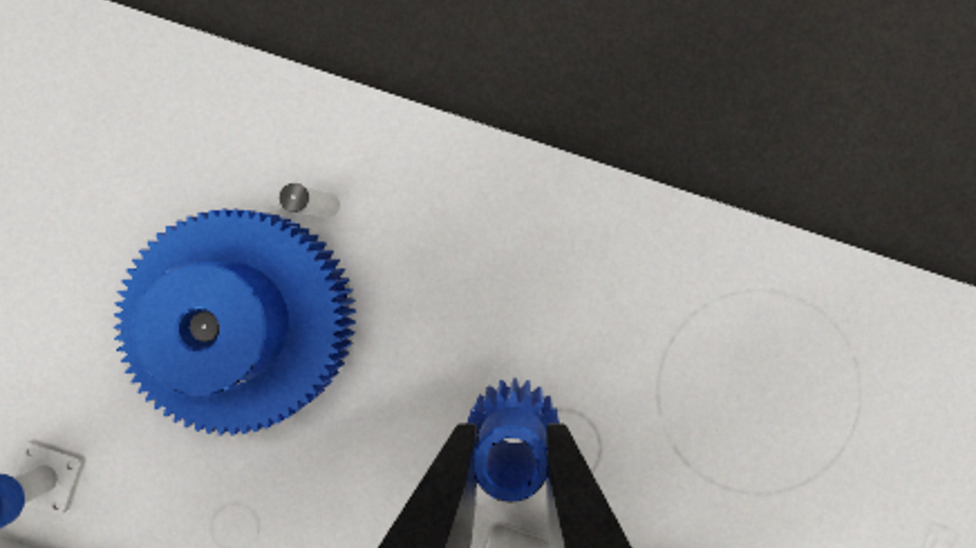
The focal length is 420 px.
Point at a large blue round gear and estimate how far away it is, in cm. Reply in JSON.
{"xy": [195, 381], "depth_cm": 10.5}
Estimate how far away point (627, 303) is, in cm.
12.7
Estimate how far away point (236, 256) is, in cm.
11.6
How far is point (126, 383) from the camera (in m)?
0.126
